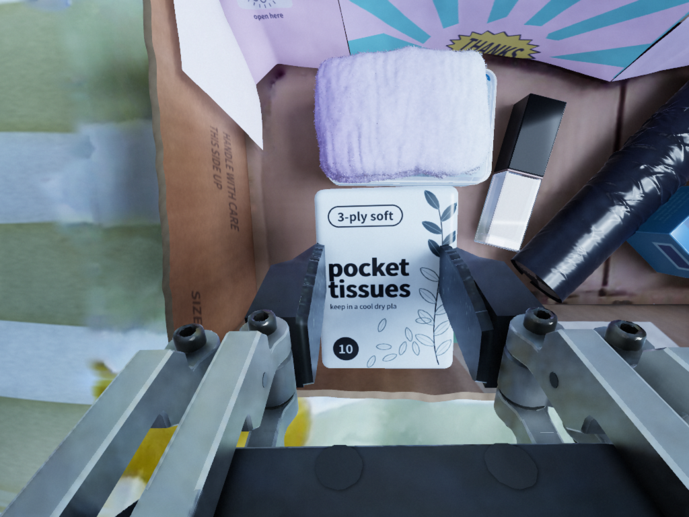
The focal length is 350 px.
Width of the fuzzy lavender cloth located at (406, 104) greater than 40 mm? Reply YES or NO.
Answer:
YES.
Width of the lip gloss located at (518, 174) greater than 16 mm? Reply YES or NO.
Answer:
YES.
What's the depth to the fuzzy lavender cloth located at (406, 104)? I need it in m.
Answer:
Maybe 0.152 m.
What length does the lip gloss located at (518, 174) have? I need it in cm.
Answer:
8.3 cm or so.
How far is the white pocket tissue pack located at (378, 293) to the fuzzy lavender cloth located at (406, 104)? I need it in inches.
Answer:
I get 3.4 in.
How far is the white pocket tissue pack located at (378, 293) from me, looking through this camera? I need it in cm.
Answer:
11.8 cm, roughly.
